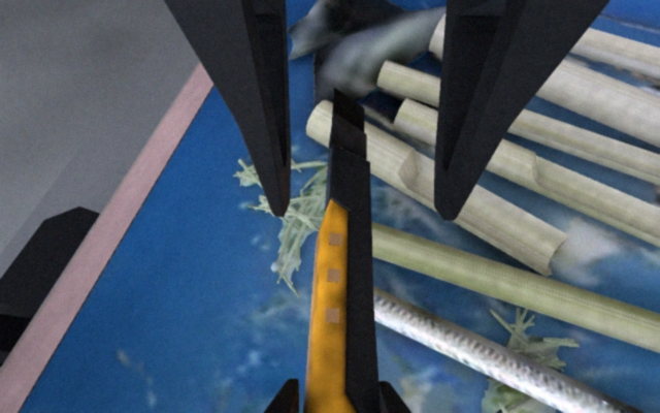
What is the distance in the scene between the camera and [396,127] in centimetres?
25.9

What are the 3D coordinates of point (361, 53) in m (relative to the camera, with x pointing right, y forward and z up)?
(0.027, 0.288, 0.130)

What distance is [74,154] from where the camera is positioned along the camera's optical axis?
4.079ft

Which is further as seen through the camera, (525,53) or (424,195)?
(424,195)

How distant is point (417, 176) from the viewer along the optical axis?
0.797 feet

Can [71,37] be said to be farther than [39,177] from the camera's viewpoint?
Yes

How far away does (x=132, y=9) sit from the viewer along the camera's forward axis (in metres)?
1.57

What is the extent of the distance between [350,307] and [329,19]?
0.29 m

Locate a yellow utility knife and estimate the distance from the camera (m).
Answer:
(347, 247), 0.113 m

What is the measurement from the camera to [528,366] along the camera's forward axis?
0.590 ft

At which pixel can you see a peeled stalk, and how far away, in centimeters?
(514, 224), 22.7 centimeters

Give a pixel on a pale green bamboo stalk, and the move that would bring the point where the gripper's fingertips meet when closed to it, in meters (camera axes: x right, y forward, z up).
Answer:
[625, 321], offset (0.162, 0.088, -0.007)

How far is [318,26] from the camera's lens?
312 mm

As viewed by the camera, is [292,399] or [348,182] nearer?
[292,399]

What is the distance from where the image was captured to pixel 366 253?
113mm

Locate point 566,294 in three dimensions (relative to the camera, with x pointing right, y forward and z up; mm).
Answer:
(136, 195, -51)

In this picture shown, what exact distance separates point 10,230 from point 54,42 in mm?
886

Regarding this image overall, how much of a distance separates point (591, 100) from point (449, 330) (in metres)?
0.21

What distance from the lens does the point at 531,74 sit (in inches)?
2.89

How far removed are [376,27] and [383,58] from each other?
0.03 meters
